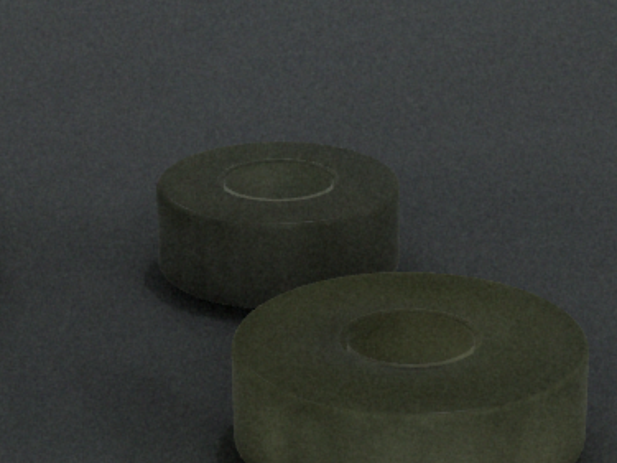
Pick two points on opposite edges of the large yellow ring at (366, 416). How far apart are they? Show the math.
Physical size ≈ 5.7 cm
Edges: (232, 393), (587, 393)
Size in the image = 587 − 232 = 355 px
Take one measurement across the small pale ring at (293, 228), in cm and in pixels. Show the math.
Physical size ≈ 4.6 cm
Edges: (157, 224), (399, 224)
Size in the image = 399 − 157 = 242 px
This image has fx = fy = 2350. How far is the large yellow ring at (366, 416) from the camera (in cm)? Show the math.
Distance from the camera = focal length × physical size ÷ size in the image = 2350 × 5.7 ÷ 355 = 37.7 cm
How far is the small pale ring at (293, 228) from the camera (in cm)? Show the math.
Distance from the camera = focal length × physical size ÷ size in the image = 2350 × 4.6 ÷ 242 = 44.7 cm
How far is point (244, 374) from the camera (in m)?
0.378
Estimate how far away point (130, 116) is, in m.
0.549
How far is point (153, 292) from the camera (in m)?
0.454
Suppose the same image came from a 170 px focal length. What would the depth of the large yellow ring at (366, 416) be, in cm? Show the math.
Distance from the camera = focal length × physical size ÷ size in the image = 170 × 5.7 ÷ 355 = 2.7 cm
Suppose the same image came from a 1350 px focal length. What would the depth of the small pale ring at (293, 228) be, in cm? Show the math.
Distance from the camera = focal length × physical size ÷ size in the image = 1350 × 4.6 ÷ 242 = 25.7 cm
